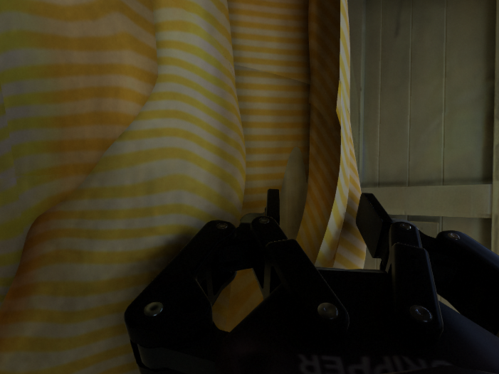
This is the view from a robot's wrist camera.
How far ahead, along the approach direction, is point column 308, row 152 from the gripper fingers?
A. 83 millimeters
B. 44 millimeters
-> B
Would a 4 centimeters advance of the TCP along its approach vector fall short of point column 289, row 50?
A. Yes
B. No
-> A
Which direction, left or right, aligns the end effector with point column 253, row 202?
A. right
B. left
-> B
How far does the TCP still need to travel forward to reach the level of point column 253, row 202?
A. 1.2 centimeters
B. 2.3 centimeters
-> B
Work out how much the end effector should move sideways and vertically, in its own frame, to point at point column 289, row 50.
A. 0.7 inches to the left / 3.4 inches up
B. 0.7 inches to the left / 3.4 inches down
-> A
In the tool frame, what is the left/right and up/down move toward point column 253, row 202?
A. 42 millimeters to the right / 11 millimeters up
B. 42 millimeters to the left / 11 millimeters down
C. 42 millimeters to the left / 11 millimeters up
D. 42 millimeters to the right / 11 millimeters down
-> B
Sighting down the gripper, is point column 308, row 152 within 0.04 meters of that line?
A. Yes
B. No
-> A
